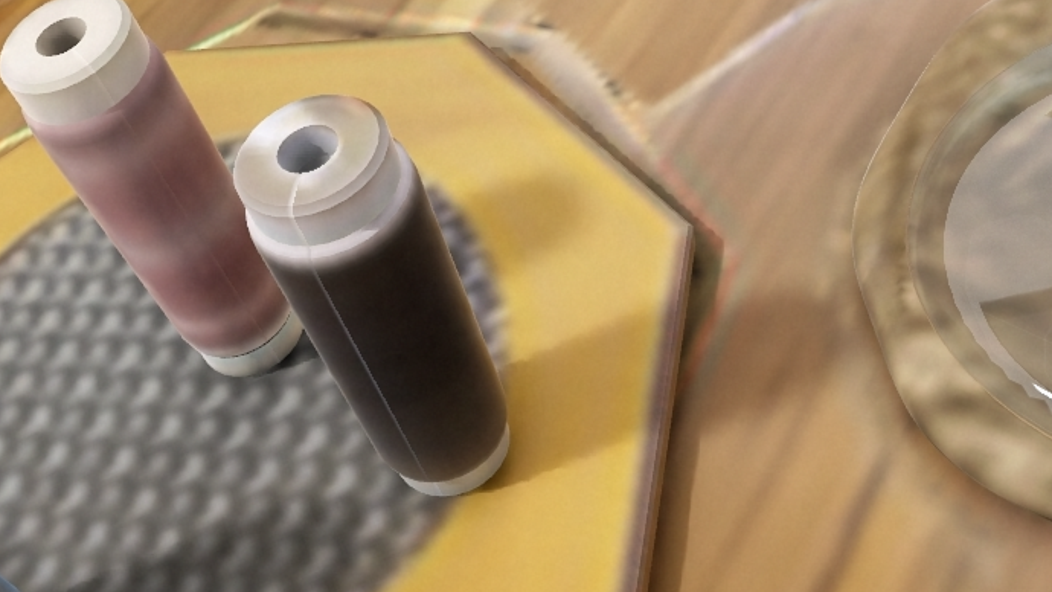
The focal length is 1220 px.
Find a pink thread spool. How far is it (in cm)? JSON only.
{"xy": [83, 113], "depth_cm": 12.9}
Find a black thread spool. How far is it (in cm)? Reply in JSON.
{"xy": [352, 196], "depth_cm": 10.8}
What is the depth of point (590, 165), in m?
0.17
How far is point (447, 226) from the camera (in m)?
0.17
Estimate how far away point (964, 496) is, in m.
0.14
